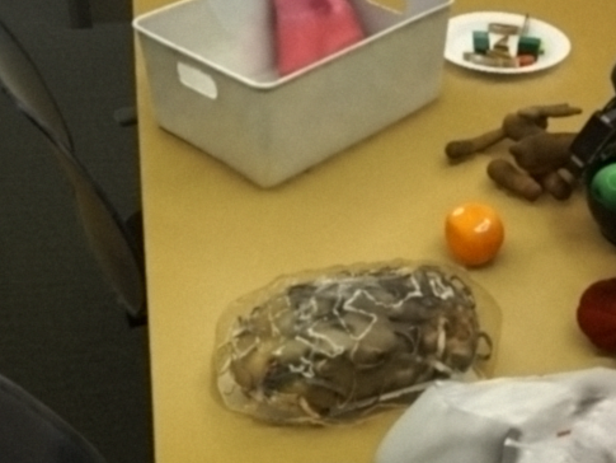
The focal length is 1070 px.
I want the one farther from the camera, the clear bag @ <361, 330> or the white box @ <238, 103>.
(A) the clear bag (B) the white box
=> (B)
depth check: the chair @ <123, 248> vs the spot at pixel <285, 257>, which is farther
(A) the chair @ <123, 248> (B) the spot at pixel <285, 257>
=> (A)
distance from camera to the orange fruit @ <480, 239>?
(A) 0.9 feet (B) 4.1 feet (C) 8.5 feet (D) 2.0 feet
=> (B)
